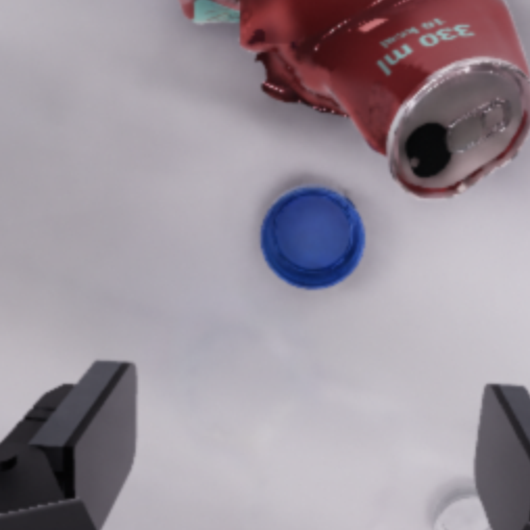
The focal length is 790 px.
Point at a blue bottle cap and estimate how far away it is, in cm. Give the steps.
Position in the image: (305, 249)
Edge pixels: (312, 183), (312, 290)
Span in the image = 290 - 183 = 107 px
True span ≈ 4.1 cm
Distance from the camera = focal length · true span / span in the image = 790 · 4.1 / 107 = 30.3 cm
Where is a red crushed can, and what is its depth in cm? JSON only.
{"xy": [410, 97], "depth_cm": 24.1}
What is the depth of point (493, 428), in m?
0.14
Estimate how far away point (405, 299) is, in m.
0.32
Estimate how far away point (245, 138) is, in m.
0.30
